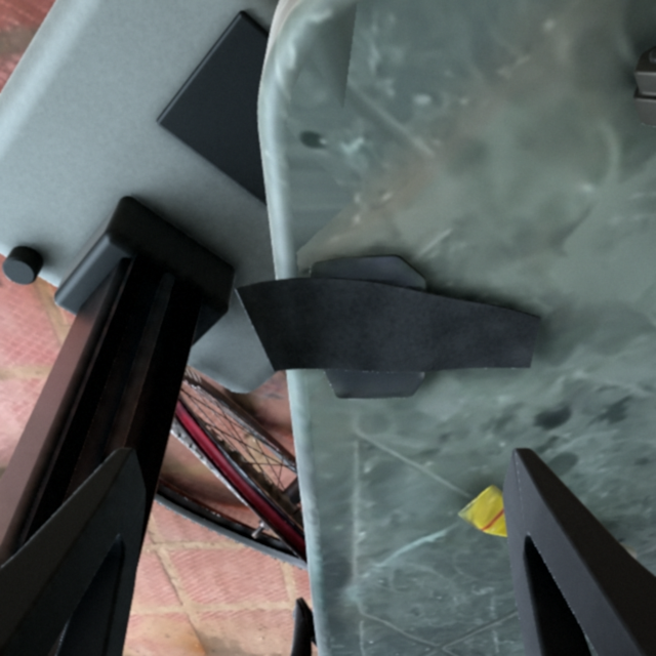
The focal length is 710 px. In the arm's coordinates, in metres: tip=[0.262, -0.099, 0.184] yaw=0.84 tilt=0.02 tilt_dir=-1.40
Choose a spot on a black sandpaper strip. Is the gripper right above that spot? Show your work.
Black sandpaper strip: at (501, 336)
Spot straight below the gripper: (330, 180)
Error right in the image ≈ 0.062 m
Error up in the image ≈ -0.062 m
Image right, in the arm's axes = (cos(yaw), sin(yaw)) = (cos(0.84), sin(0.84)) = (0.667, 0.745)
Image up, in the arm's axes = (-sin(yaw), cos(yaw)) = (-0.745, 0.667)
Move = error right × image right + error up × image up = 0.062 × (0.667, 0.745) + (-0.062) × (-0.745, 0.667) = (0.088, 0.005) m
New position = tip + move = (0.262, -0.099) + (0.088, 0.005) = (0.350, -0.094) m
Distance to move = √(0.088² + 0.005²) = 0.088 m
Lined up (within 0.02 m)? 0.088 ≥ 0.02, so no
